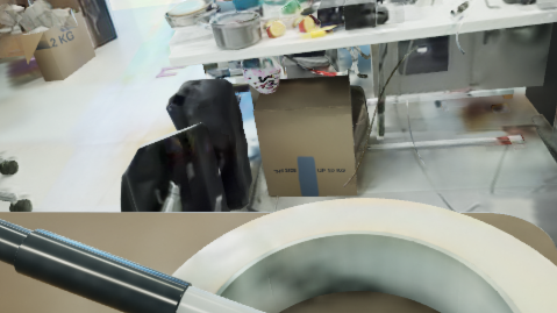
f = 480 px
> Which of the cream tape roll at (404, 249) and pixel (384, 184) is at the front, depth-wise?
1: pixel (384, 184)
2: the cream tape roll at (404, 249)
2
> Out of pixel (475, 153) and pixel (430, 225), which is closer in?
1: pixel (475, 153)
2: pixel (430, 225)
2
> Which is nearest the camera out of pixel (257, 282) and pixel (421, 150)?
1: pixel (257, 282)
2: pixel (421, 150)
1
